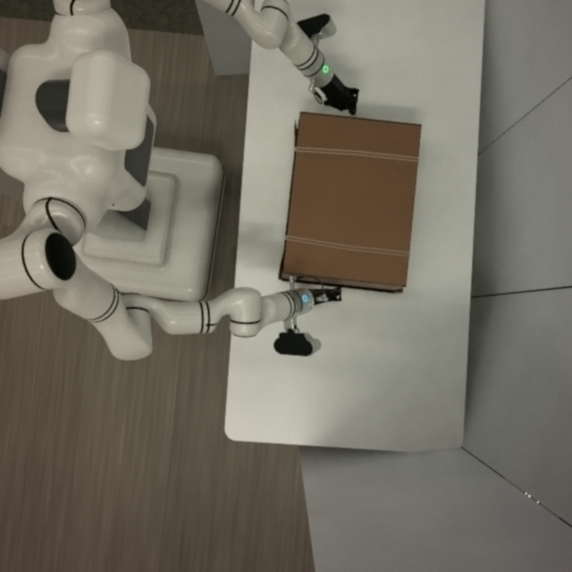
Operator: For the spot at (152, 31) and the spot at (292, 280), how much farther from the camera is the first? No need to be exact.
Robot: 3 feet
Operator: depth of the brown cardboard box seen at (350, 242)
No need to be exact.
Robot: 4 feet
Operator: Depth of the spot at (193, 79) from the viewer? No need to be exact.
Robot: 7 feet
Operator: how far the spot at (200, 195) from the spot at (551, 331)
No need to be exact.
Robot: 4 feet
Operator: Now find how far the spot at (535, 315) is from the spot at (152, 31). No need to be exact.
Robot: 6 feet
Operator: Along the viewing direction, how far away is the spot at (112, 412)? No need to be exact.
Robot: 7 feet
